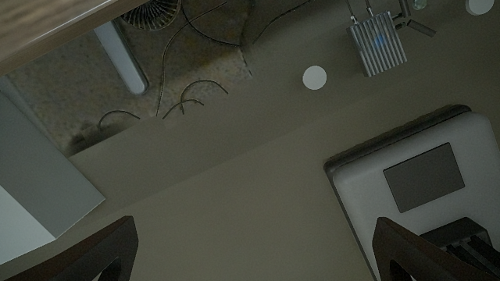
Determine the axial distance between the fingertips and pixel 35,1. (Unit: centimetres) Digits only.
11.2
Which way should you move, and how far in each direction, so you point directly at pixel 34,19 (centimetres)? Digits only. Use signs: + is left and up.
(13.5, 6.3)
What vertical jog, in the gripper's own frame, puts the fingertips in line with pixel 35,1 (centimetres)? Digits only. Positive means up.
7.3
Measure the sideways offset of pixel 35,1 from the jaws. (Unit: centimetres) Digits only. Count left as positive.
13.3
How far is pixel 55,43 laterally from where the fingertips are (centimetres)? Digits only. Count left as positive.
13.3
